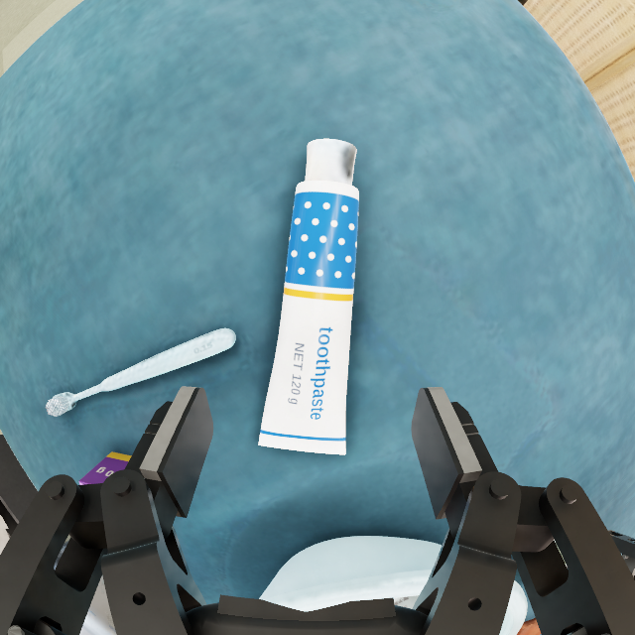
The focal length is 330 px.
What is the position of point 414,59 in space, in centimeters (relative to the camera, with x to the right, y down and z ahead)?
(7.3, -19.6, 19.0)

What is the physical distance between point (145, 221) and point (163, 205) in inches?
0.68

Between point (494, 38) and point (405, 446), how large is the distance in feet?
1.153

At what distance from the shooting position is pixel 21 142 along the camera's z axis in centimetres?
19.1

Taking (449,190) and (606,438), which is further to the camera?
(606,438)

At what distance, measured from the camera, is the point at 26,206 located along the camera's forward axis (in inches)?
7.80

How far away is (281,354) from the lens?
0.629 feet

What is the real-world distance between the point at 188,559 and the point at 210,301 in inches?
9.54

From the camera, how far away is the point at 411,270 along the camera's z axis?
208mm

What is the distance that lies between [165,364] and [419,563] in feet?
0.730

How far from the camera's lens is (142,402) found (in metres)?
0.216

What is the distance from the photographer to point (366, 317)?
0.211 meters

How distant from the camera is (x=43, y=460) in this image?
224 mm

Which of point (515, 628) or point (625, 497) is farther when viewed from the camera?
point (625, 497)

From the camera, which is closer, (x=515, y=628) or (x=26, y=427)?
(x=515, y=628)

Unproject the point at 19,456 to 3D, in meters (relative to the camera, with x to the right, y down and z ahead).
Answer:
(-0.313, 0.146, 0.224)

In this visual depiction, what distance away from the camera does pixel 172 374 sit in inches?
8.42
